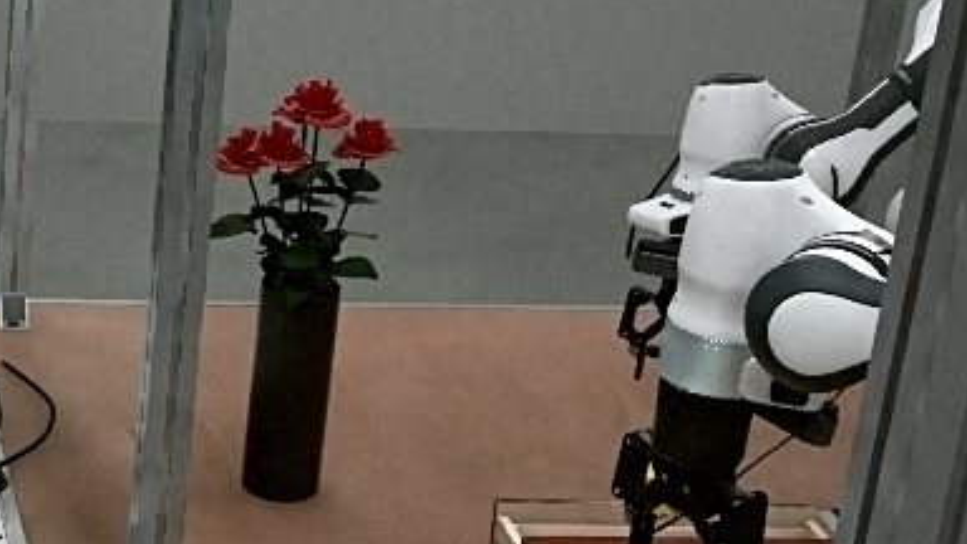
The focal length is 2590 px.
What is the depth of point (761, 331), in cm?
187.5
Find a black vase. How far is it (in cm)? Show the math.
Pixel: (275, 474)
Edge pixels: (249, 385), (329, 394)
Size in the image = √((329 − 249)² + (394 − 385)²) = 81 px
Physical size ≈ 8.9 cm
Depth = focal length × physical size / size in the image = 2590 × 8.9 / 81 = 284.6 cm
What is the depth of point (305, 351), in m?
2.834
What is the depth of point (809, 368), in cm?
186.4
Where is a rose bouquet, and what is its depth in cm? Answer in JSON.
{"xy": [298, 263], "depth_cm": 280.9}
